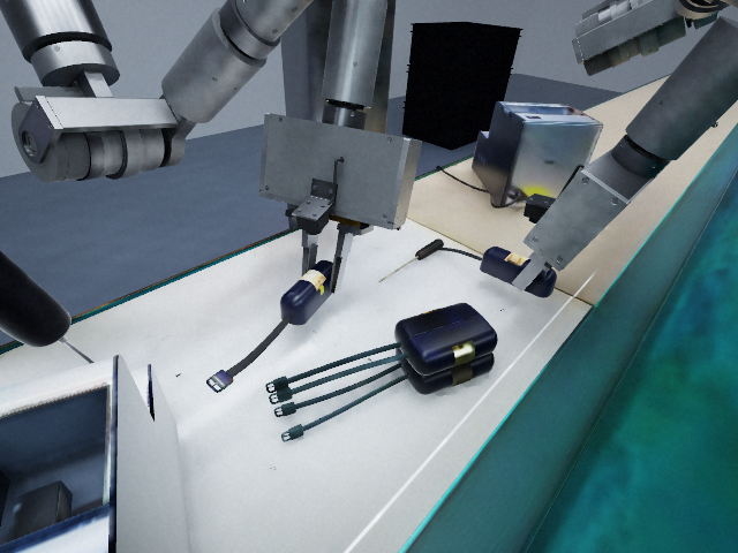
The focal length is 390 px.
### What's the z-distance of point 170,332 from the camera?
16.5 inches

### Camera distance of the black cylinder at pixel 38,318?
10.4 inches

### depth of point 150,371
10.9 inches

### Distance of point 589,254 from the lens?
23.2 inches

### Work out how far the black cylinder at pixel 38,318 is from point 110,245.
78.5 inches

### Which of the two, point 17,317 or point 702,125, is further from the camera?
point 702,125

